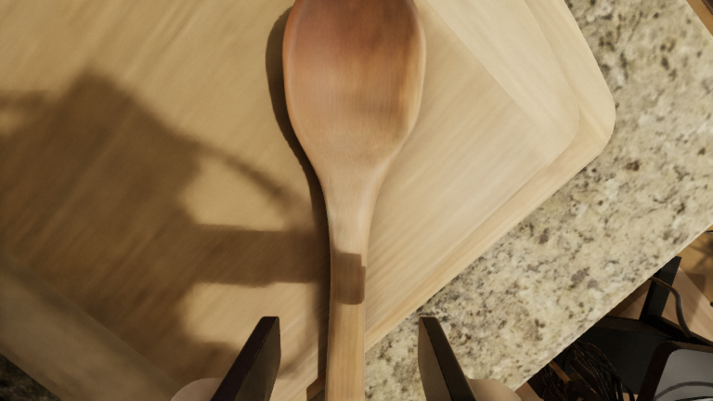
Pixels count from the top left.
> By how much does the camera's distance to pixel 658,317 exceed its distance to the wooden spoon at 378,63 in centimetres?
approximately 90.3 centimeters
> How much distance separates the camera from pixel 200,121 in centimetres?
approximately 14.3 centimeters
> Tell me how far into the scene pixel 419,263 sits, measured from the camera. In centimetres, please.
approximately 15.8 centimeters
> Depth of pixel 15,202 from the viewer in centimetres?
approximately 14.8 centimeters
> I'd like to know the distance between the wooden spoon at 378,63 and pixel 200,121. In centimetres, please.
approximately 10.5 centimeters
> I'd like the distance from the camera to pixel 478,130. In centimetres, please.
approximately 14.6 centimeters
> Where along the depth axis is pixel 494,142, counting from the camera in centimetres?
approximately 14.8 centimeters
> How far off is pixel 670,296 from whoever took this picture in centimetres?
approximately 113.0 centimeters
